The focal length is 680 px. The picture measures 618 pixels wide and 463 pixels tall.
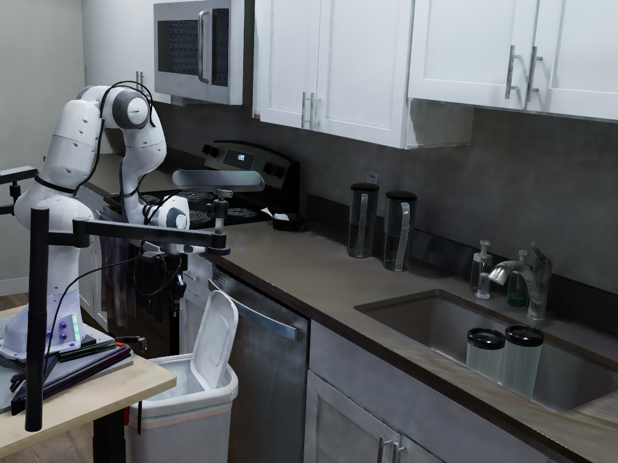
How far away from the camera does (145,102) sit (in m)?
1.767

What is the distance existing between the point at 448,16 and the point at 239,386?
56.25 inches

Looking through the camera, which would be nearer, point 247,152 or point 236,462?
point 236,462

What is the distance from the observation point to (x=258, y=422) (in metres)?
2.348

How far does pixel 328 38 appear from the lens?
2.306 meters

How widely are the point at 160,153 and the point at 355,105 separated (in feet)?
2.254

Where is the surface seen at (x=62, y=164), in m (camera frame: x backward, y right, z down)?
(-1.672, -0.607, -0.164)

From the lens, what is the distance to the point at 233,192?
11.208 feet

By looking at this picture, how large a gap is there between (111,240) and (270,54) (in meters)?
1.108

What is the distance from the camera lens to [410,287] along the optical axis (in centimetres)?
219.8

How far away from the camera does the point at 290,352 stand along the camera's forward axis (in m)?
2.133

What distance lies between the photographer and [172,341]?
285.4 cm

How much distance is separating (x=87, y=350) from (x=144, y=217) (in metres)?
0.439

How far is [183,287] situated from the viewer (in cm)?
208.2

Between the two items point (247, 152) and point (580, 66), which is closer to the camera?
point (580, 66)

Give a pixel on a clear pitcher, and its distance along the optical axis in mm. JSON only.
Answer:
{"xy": [402, 219], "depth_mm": 2297}

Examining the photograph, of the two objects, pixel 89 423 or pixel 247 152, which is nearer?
pixel 89 423

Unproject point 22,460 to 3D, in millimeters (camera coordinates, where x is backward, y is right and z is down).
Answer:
(-2726, -1152, 921)
